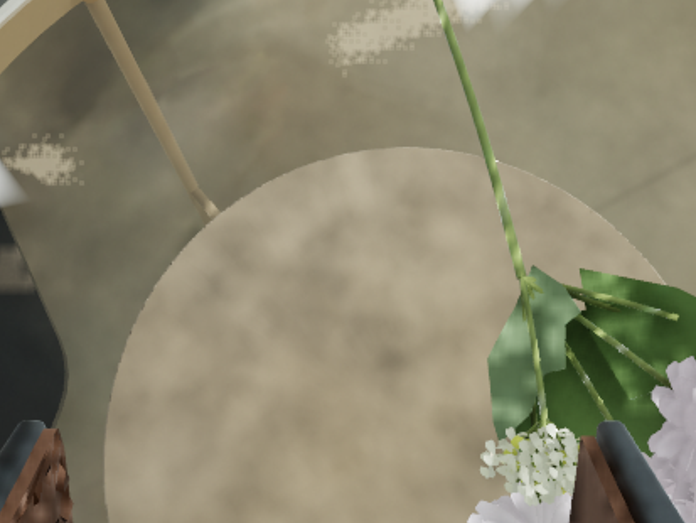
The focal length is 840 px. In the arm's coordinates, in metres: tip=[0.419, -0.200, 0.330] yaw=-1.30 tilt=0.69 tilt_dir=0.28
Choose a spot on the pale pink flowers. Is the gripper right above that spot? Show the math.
Pale pink flowers: pixel (691, 366)
Spot straight below the gripper: (329, 486)
Offset right in the picture ≈ 0.129 m
Offset up in the picture ≈ 0.041 m
Picture right, in the arm's axes = (cos(yaw), sin(yaw)) = (cos(-1.30), sin(-1.30)) = (0.267, -0.964)
Picture up, in the arm's axes = (-sin(yaw), cos(yaw)) = (0.964, 0.267)
Move = offset right × picture right + offset up × picture up = 0.129 × (0.267, -0.964) + 0.041 × (0.964, 0.267) = (0.074, -0.113) m
New position = tip + move = (0.419, -0.200) + (0.074, -0.113) = (0.493, -0.313) m
Distance to move = √(0.074² + (-0.113)²) = 0.135 m
Lined up (within 0.02 m)? 0.135 ≥ 0.02, so no
